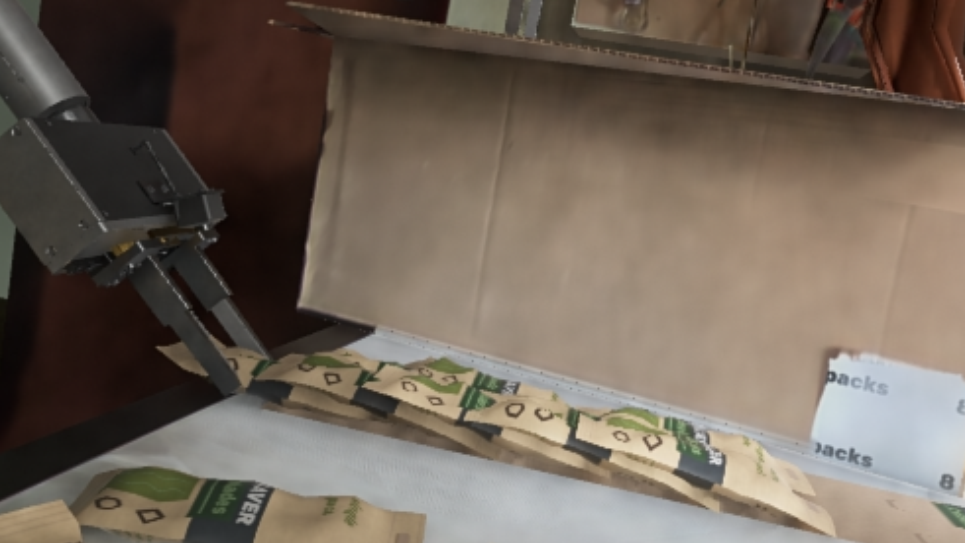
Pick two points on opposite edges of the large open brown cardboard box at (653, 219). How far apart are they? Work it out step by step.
Physical size ≈ 26.4 cm
Edge pixels: (627, 404), (677, 61)
Size in pixels = √((677 − 627)² + (404 − 61)²) = 347 px
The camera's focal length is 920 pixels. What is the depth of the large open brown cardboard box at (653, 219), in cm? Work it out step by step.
Depth = focal length × physical size / size in pixels = 920 × 26.4 / 347 = 70.0 cm
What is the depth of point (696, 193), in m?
0.687
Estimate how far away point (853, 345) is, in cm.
64.9
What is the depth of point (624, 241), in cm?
71.3
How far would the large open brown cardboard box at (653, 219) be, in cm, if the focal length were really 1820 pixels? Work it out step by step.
Depth = focal length × physical size / size in pixels = 1820 × 26.4 / 347 = 138.5 cm
